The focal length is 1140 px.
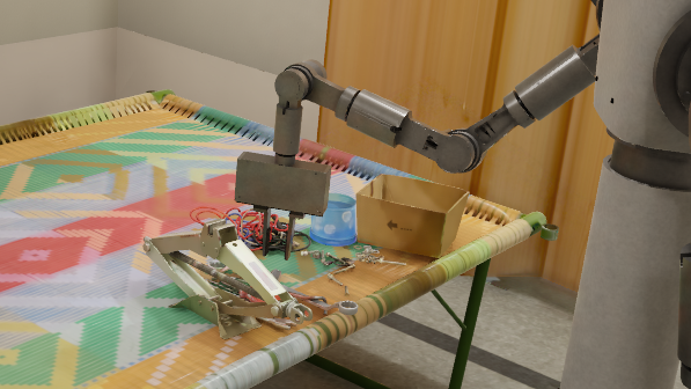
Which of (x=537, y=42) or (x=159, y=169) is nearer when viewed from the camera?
(x=159, y=169)

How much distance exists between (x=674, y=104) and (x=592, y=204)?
1.880 meters

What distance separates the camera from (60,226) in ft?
7.369

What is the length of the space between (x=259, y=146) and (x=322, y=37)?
3.677 ft

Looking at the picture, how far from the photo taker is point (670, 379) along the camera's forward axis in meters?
1.609

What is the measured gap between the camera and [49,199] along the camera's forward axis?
236.8 centimetres

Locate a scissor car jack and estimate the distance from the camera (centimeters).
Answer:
[210, 299], 194.9 centimeters

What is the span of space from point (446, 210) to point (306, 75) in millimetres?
514

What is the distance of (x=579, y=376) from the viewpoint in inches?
64.00

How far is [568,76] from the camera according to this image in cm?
189.8

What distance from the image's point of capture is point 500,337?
2.956m

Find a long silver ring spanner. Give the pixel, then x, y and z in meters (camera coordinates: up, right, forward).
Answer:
(351, 305), at (-0.191, 0.010, 1.961)

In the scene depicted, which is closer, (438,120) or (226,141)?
(226,141)

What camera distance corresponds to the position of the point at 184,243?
1.945 m

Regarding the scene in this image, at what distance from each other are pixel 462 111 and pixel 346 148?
433 millimetres

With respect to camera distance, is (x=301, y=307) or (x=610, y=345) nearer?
(x=610, y=345)

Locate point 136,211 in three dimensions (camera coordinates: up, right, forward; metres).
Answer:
(-0.035, -0.434, 2.356)

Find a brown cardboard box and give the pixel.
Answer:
(401, 208)

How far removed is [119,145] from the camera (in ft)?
8.947

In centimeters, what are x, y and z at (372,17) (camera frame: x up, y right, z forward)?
(50.7, 7.6, 326.7)
